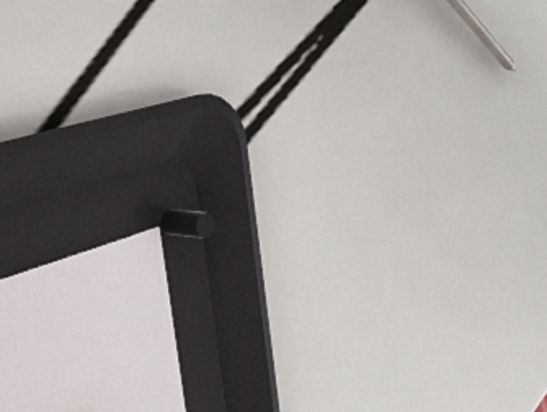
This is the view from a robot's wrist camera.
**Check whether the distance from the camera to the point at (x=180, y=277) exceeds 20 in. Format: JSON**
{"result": false}

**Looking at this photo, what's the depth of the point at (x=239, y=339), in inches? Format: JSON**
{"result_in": 9.4}

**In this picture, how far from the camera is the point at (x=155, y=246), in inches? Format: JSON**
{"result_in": 8.7}

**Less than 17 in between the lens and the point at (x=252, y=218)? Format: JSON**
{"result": true}

